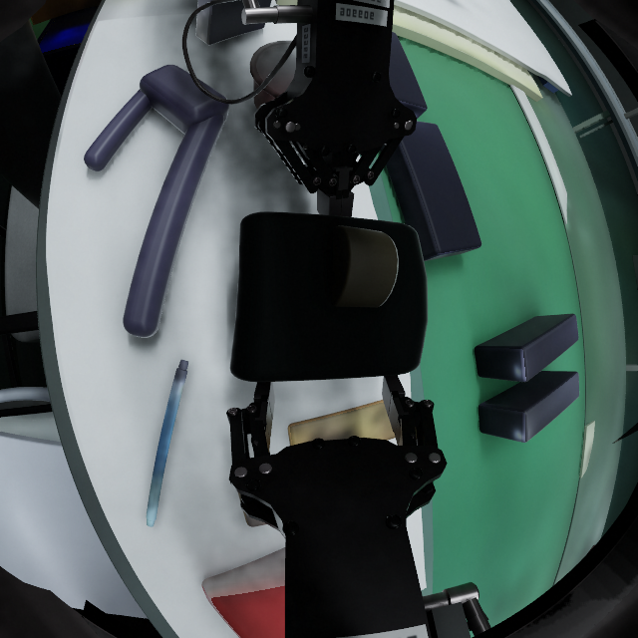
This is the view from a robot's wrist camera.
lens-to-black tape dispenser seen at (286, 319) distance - 154 mm.
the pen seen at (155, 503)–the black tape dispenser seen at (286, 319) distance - 166 mm.
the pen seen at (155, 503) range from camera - 173 mm.
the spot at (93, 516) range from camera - 161 mm.
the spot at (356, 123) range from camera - 141 mm.
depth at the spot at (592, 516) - 430 mm.
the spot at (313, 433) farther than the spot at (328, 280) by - 57 mm.
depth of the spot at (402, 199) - 260 mm.
